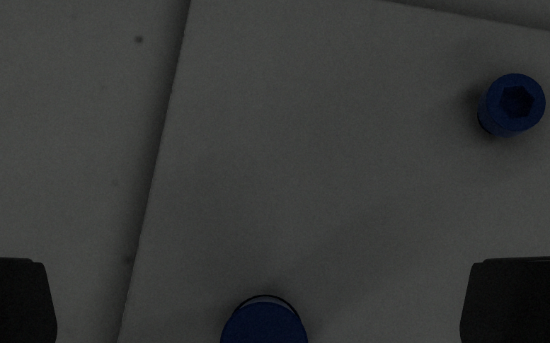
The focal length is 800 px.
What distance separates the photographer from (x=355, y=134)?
186 millimetres

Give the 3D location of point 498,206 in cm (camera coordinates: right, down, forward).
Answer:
(5.1, 0.8, 18.4)

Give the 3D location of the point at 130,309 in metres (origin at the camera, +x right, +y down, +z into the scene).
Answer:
(-0.033, 0.031, 0.180)

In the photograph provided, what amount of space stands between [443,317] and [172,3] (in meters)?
0.102

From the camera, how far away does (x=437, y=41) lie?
19.0 centimetres

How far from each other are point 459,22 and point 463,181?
3.8cm

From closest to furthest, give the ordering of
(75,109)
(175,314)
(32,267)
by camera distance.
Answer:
(32,267) → (175,314) → (75,109)

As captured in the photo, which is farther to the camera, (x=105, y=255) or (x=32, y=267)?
(x=105, y=255)

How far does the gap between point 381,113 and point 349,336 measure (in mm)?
52

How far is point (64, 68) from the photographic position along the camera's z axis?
20.2 cm

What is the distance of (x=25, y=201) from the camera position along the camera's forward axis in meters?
0.197

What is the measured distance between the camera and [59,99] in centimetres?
20.1

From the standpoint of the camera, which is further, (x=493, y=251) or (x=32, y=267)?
(x=493, y=251)

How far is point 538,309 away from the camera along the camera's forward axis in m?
0.072

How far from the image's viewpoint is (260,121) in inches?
7.34

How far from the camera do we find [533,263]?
73mm

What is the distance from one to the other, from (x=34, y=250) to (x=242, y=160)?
5.7cm

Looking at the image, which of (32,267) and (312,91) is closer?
(32,267)

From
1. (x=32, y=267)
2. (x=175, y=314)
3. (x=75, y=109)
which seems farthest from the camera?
(x=75, y=109)

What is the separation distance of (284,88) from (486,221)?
0.056m

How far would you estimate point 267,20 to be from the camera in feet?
0.623

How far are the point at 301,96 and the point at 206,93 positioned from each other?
0.88 inches

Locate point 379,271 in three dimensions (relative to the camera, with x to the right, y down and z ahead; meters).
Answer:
(0.024, 0.023, 0.182)
